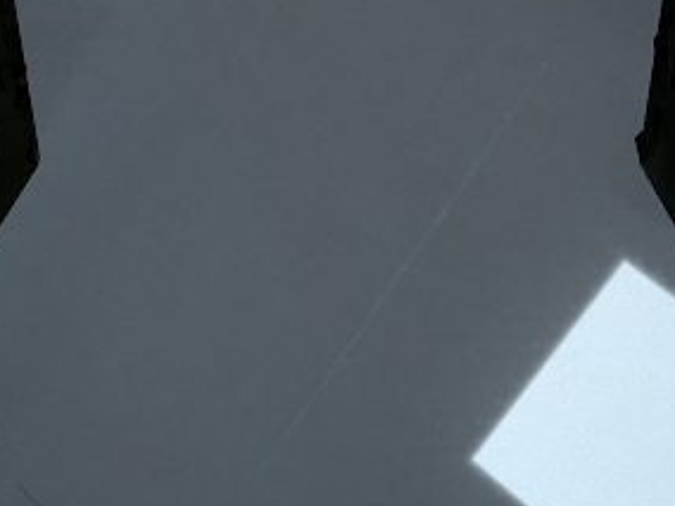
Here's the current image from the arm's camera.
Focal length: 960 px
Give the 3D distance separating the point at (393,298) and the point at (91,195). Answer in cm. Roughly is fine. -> about 13 cm
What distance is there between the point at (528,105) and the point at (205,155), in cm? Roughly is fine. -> about 12 cm
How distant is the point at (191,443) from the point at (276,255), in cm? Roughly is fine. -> about 8 cm
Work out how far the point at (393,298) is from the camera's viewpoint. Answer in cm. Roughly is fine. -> about 33 cm
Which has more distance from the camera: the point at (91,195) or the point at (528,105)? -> the point at (91,195)
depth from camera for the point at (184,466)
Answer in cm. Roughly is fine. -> about 38 cm
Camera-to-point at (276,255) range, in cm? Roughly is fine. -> about 35 cm
